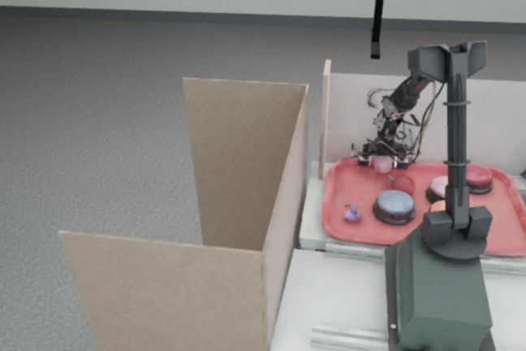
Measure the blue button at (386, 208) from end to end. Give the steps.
Actual size ≈ 8.5 cm
Opposite edges: (372, 208), (414, 208)
Size in pixels = 414 − 372 = 42 px
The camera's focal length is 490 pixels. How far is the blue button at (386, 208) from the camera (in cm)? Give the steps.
Distance = focal length × actual size ÷ size in pixels = 490 × 8.5 ÷ 42 = 99.2 cm
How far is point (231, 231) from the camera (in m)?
1.389
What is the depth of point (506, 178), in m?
1.104
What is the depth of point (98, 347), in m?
0.834
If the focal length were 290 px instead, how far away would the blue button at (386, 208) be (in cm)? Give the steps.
Distance = focal length × actual size ÷ size in pixels = 290 × 8.5 ÷ 42 = 58.7 cm
